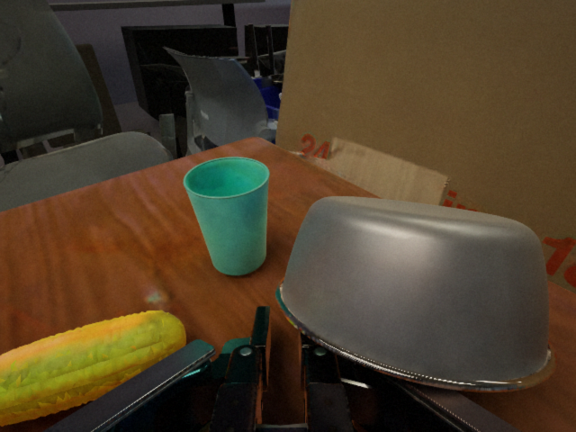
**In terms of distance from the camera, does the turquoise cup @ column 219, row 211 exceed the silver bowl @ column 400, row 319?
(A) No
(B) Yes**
B

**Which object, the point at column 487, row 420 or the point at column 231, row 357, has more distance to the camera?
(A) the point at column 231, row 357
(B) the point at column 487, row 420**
A

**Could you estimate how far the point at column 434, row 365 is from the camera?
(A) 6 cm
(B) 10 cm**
B

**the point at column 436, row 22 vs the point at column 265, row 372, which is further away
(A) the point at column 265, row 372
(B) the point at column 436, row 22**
B

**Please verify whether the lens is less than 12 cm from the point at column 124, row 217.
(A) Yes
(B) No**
B

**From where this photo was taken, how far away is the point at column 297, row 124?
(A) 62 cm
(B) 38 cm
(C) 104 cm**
B

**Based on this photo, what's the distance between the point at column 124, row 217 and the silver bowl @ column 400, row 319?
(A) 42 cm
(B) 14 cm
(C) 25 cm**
C

